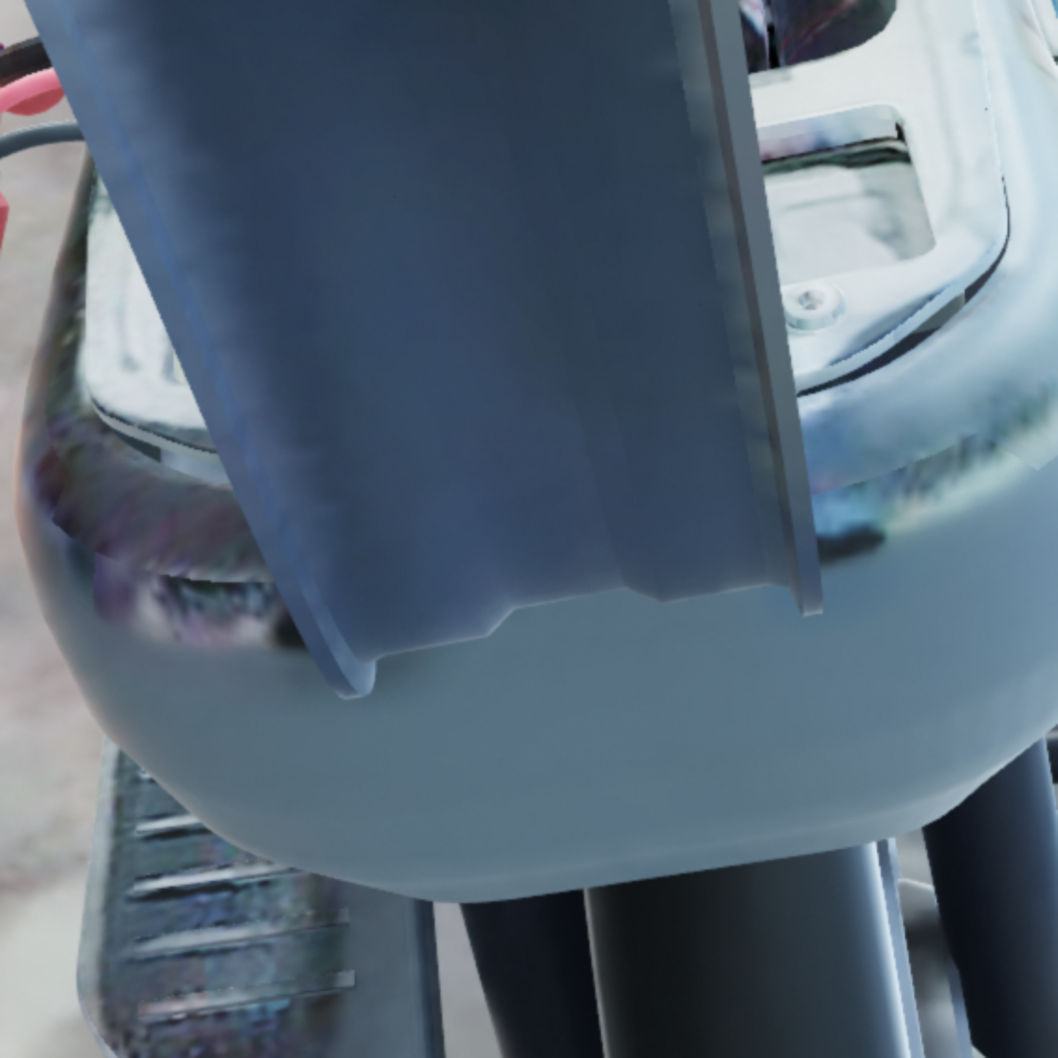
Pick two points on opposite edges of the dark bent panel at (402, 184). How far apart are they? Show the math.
Real span ~ 6.7 cm
Endpoints: (121, 226), (757, 133)
Span in pixels = sqrt((757 - 121)**2 + (226 - 133)**2) = 643 px
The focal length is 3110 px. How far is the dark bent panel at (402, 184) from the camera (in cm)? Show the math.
Distance from the camera = focal length * real span / span in pixels = 3110 * 6.7 / 643 = 32.4 cm
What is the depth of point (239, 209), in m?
0.332
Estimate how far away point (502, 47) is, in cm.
31.9
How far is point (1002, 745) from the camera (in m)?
0.483
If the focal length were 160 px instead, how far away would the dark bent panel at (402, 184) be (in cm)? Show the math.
Distance from the camera = focal length * real span / span in pixels = 160 * 6.7 / 643 = 1.7 cm
